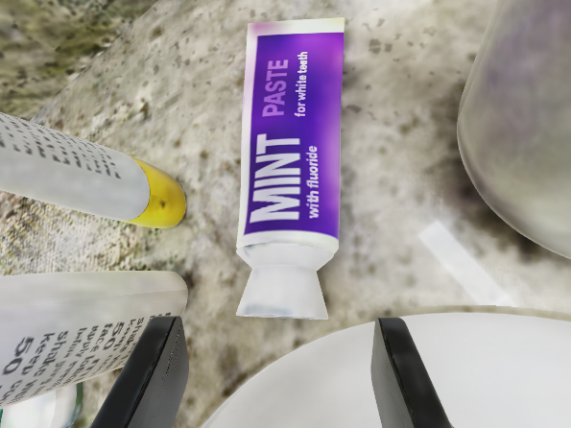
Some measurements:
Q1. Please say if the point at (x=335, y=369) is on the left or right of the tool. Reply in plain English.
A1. For the point at (x=335, y=369), it's right.

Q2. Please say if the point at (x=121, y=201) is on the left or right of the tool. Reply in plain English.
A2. For the point at (x=121, y=201), it's left.

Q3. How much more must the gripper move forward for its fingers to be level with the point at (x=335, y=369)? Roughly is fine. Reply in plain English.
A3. Around 0.09 metres forward.

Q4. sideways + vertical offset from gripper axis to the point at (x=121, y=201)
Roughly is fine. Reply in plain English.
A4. Aligning the claw with the point at (x=121, y=201) in the end effector's frame takes 0.06 metres left and 0.02 metres up.

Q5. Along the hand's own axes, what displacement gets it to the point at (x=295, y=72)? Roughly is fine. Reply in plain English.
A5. It needs 0.00 metres right, 0.07 metres up and 0.09 metres forward.

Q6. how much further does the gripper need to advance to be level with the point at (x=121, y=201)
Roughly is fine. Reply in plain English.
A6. Looks like 0.05 metres.

